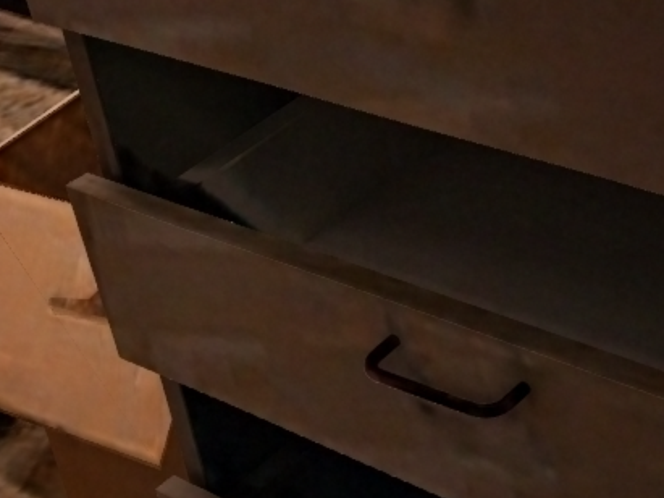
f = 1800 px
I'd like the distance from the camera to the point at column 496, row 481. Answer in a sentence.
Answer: The point at column 496, row 481 is at a depth of 987mm.
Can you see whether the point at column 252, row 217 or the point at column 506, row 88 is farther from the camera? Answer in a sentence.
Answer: Looking at the point at column 252, row 217 and the point at column 506, row 88, the one further back is the point at column 252, row 217.
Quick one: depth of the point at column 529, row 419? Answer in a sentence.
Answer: Judging by eye, the point at column 529, row 419 is 940mm from the camera.
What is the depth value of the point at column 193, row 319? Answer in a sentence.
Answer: The distance from the camera to the point at column 193, row 319 is 1118mm.
